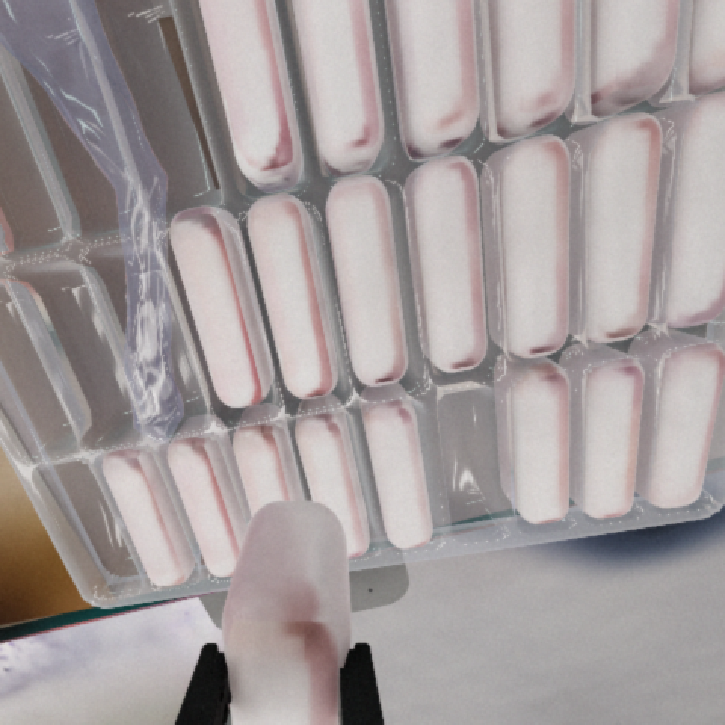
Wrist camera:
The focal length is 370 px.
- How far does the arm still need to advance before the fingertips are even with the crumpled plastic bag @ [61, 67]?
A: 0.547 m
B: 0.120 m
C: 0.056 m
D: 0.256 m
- B
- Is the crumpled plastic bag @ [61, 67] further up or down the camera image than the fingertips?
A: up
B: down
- A
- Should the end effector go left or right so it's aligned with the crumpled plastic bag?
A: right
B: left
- B
